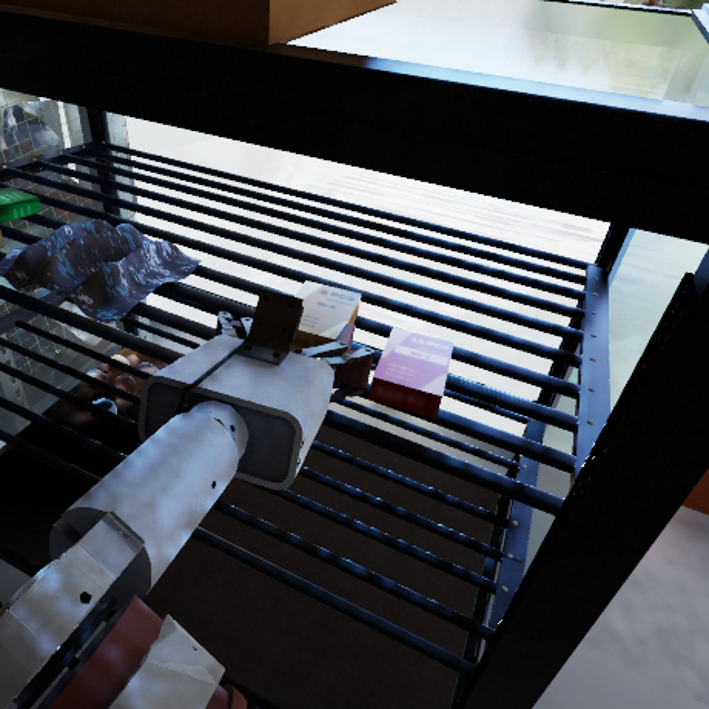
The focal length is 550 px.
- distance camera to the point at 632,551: 0.341 m
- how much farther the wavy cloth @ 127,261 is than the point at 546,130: 0.295 m
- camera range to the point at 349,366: 0.389 m
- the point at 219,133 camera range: 0.274 m
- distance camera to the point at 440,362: 0.463 m
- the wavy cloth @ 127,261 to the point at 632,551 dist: 0.465 m
